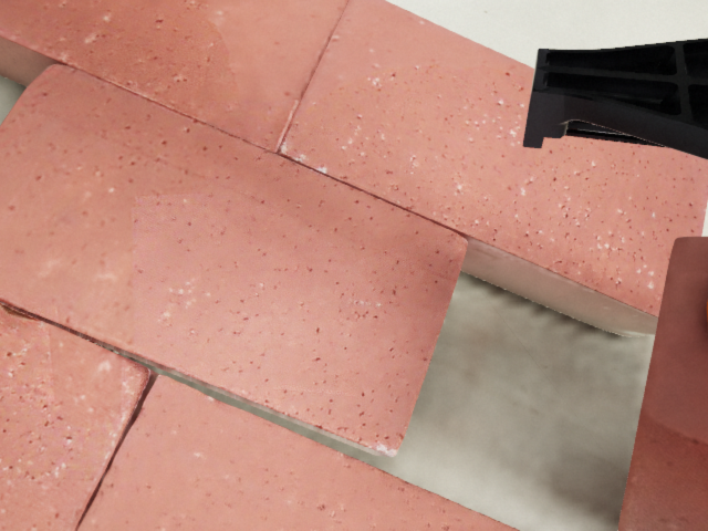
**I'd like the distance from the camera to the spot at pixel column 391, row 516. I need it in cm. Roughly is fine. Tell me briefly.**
Depth: 27 centimetres.

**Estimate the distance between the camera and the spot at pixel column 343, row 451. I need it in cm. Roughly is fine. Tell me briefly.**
About 32 centimetres.

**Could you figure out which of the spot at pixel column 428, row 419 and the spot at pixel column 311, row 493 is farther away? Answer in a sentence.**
That's the spot at pixel column 428, row 419.

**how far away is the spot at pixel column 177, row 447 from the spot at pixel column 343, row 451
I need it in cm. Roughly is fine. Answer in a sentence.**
It's about 10 centimetres.

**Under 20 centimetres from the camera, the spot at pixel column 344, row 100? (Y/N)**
N.

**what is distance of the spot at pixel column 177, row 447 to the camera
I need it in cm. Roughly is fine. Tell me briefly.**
Maybe 26 centimetres.

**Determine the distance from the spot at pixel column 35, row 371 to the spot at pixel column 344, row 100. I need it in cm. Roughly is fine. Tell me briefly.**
approx 20 centimetres

